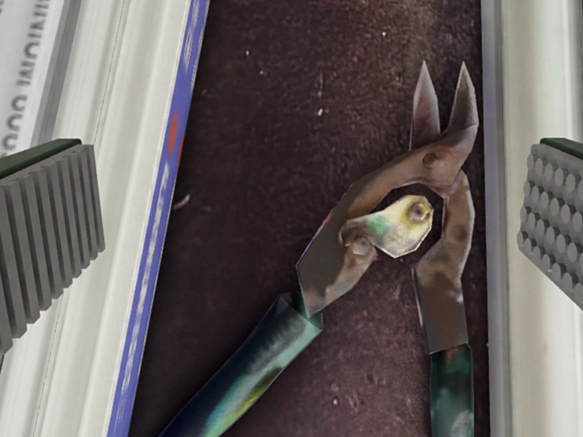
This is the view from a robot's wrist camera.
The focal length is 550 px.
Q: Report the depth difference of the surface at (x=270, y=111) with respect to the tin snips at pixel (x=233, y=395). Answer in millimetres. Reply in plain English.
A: From the camera, the surface at (x=270, y=111) is more distant than the tin snips at pixel (x=233, y=395) by 39 millimetres.
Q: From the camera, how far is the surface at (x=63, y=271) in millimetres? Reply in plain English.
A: From the viewpoint of this photo, the surface at (x=63, y=271) is 93 millimetres away.
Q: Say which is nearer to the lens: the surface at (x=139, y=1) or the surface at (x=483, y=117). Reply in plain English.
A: Of the surface at (x=139, y=1) and the surface at (x=483, y=117), the lower depth value goes to the surface at (x=139, y=1).
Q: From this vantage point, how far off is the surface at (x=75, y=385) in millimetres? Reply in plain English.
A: The surface at (x=75, y=385) lies at roughly 226 millimetres from the camera.
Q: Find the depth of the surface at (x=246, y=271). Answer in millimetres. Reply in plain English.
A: The surface at (x=246, y=271) appears at a camera distance of 285 millimetres.
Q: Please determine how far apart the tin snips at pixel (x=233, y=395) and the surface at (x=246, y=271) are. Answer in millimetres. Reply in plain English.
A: distance from the tin snips at pixel (x=233, y=395) to the surface at (x=246, y=271) is roughly 62 millimetres
